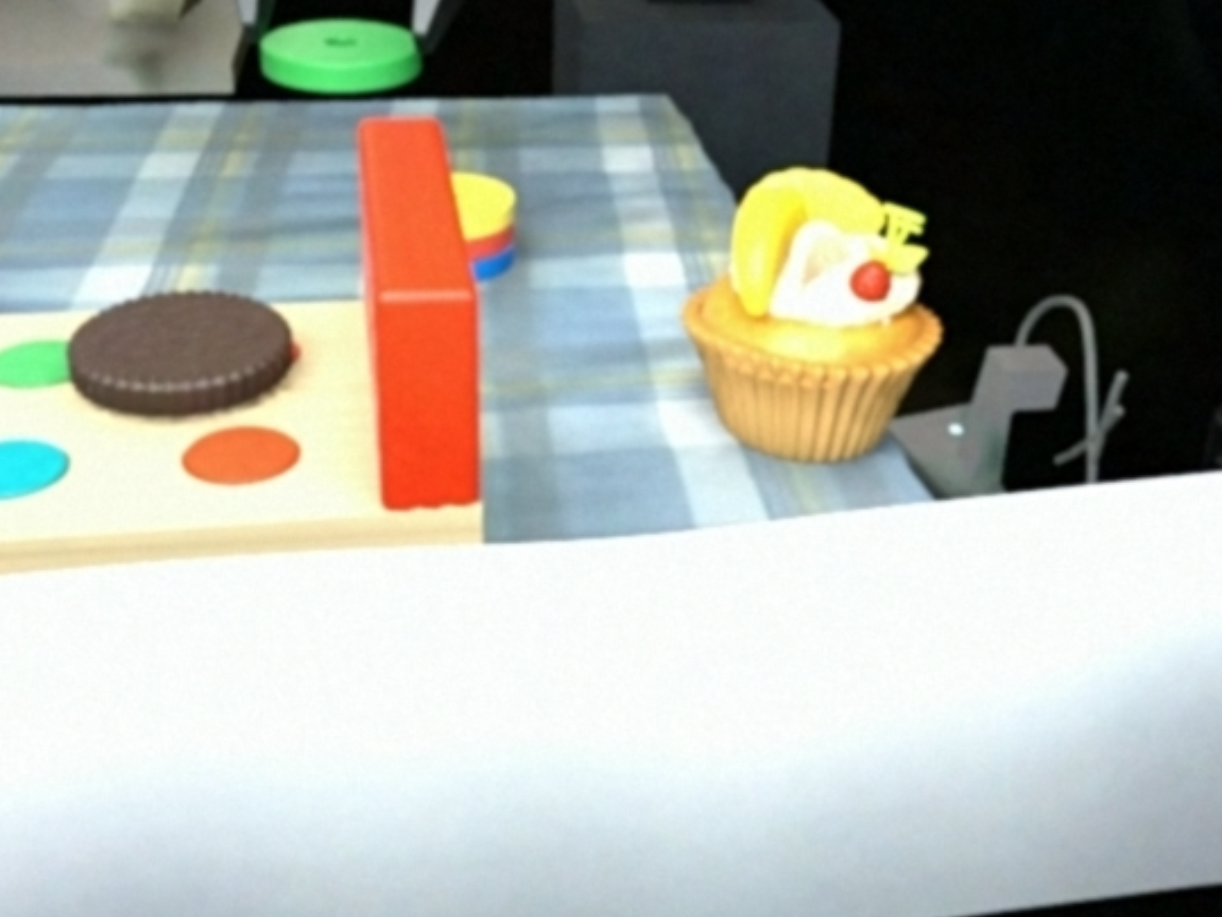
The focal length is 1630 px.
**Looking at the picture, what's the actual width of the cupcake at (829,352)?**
58 millimeters, roughly.

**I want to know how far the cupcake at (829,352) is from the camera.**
About 435 millimeters.

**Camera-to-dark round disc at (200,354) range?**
It's roughly 336 millimeters from the lens.

